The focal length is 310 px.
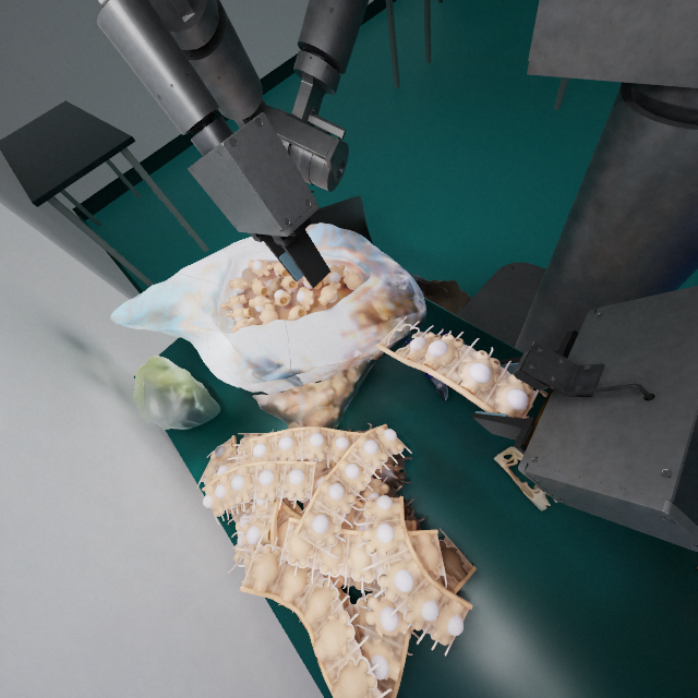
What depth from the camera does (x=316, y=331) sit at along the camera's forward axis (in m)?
0.48

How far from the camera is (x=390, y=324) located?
1.514 feet

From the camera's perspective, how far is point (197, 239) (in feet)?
6.61

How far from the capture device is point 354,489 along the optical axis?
41.8 cm

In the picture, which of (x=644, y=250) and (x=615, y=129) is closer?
(x=615, y=129)

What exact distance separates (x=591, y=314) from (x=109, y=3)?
427 millimetres

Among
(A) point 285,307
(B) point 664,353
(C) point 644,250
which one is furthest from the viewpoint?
(A) point 285,307

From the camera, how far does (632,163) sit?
296 millimetres

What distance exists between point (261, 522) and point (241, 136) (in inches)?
16.47

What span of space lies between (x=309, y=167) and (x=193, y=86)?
187 mm

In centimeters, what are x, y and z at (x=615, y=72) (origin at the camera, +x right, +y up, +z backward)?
(21.6, 22.4, -25.2)

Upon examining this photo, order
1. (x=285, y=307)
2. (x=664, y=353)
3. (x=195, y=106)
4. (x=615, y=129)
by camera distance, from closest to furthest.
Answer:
1. (x=664, y=353)
2. (x=195, y=106)
3. (x=615, y=129)
4. (x=285, y=307)

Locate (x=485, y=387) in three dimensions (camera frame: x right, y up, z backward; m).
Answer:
(0.130, -0.037, -0.297)

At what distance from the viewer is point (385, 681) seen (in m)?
0.33

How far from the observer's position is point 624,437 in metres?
0.18

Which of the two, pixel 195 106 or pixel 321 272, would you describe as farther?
pixel 321 272

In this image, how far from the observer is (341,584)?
1.332 ft

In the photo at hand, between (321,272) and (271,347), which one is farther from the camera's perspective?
(271,347)

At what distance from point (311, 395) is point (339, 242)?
0.28 meters

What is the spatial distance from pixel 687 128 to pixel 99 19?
45.8 centimetres

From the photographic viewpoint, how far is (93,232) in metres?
1.63

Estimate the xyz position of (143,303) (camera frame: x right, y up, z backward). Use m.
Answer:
(-0.359, 0.079, -0.545)

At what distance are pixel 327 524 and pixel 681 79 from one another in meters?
0.51
